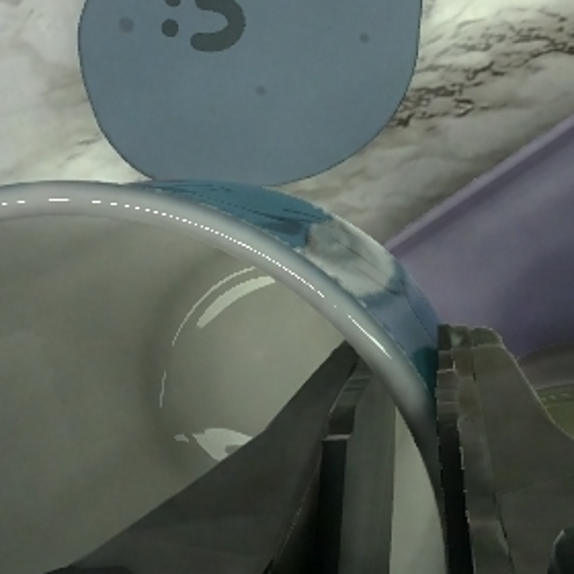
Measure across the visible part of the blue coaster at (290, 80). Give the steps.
Real span: about 8.4 cm
Opposite edges: (84, 7), (420, 28)
Span in the image = sqrt((420 - 84)^2 + (28 - 7)^2) = 337 px
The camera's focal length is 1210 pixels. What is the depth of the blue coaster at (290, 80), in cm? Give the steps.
Distance from the camera = focal length * real span / span in the image = 1210 * 8.4 / 337 = 30.2 cm
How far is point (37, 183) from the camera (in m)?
0.123
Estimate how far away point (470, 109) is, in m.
0.302
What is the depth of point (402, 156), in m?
0.305
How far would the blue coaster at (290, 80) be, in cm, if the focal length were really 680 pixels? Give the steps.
Distance from the camera = focal length * real span / span in the image = 680 * 8.4 / 337 = 16.9 cm
